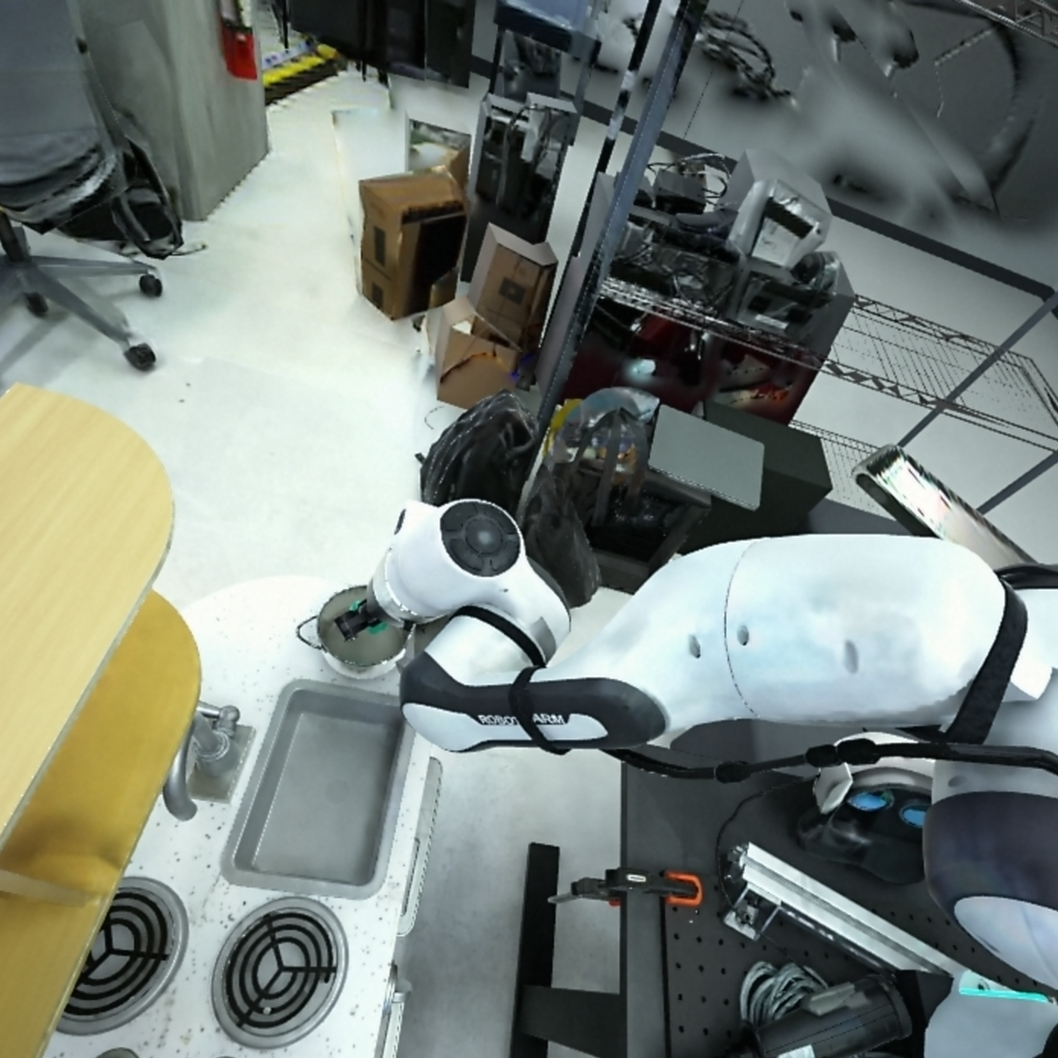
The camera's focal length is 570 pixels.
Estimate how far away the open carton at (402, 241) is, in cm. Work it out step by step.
True span ≈ 38.6 cm
Endpoints: (360, 243), (463, 240)
Span in the image = sqrt((463 - 360)^2 + (243 - 240)^2) = 103 px
Distance from the camera = focal length * true span / span in the image = 570 * 38.6 / 103 = 213.6 cm
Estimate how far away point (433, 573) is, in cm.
46.8
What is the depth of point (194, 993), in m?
0.58
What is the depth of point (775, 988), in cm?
57.2
